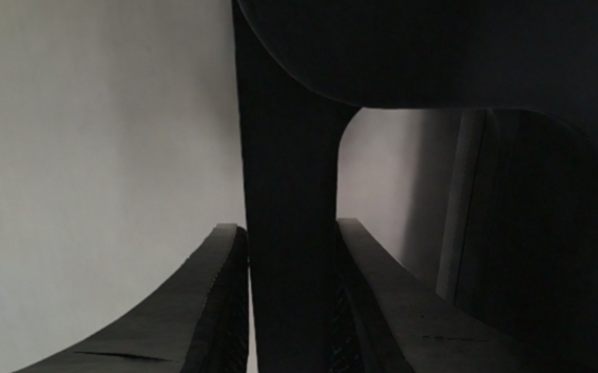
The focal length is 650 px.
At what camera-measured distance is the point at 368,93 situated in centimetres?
6.3

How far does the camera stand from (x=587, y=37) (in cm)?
6.0

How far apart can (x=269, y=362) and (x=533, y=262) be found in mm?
51

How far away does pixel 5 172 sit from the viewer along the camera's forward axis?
0.524 ft

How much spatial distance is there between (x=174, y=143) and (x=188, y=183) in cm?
1.2

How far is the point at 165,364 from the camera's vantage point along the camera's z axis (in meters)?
0.067

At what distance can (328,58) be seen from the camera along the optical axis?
0.061 meters

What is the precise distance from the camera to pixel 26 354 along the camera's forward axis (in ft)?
0.656

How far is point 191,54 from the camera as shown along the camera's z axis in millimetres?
139

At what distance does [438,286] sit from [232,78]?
2.58 inches

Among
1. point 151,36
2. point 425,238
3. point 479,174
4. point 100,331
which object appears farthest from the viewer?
point 425,238

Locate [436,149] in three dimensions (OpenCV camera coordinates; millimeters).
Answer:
(32, -9, 151)

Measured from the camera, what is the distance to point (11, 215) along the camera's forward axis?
168 mm

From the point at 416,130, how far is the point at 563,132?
7.3 centimetres

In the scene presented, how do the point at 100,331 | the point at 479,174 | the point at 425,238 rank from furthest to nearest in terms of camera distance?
the point at 425,238 → the point at 479,174 → the point at 100,331

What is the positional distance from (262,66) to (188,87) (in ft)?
0.215

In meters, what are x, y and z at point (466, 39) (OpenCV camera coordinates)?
(0.016, -0.014, 0.060)

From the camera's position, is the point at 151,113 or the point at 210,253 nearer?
the point at 210,253

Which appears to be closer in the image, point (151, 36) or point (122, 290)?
point (151, 36)

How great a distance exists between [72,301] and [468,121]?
0.126 m

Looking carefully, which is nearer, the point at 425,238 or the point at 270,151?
the point at 270,151

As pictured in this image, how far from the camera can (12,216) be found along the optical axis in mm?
168

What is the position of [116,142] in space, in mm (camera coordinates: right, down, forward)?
(-43, -10, 154)
